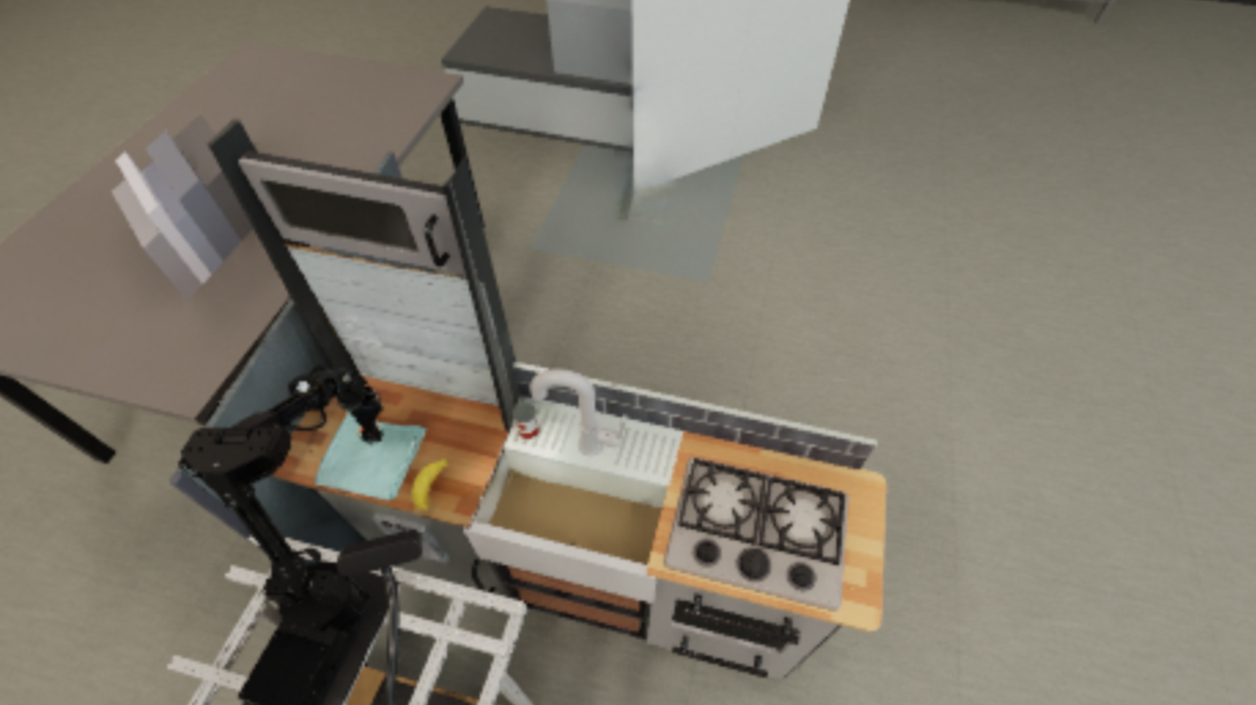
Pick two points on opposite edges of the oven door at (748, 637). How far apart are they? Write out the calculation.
Real size ≈ 31.2 cm
Edges: (649, 612), (808, 653)
Size in pixels = √((808 − 649)² + (653 − 612)²) = 164 px
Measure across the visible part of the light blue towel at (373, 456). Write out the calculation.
Real size ≈ 15.7 cm
Edges: (329, 446), (410, 465)
Size in pixels = √((410 − 329)² + (465 − 446)²) = 83 px
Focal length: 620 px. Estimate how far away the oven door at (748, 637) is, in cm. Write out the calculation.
Distance from the camera = focal length × real size / size in pixels = 620 × 31.2 / 164 = 118.0 cm
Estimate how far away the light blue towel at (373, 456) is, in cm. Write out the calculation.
Distance from the camera = focal length × real size / size in pixels = 620 × 15.7 / 83 = 117.3 cm
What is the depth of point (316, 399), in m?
0.879
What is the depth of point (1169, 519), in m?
1.667
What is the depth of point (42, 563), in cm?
156.3
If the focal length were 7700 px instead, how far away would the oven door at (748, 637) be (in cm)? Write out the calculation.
Distance from the camera = focal length × real size / size in pixels = 7700 × 31.2 / 164 = 1464.9 cm
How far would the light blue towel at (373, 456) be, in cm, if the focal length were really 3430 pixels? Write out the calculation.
Distance from the camera = focal length × real size / size in pixels = 3430 × 15.7 / 83 = 648.8 cm
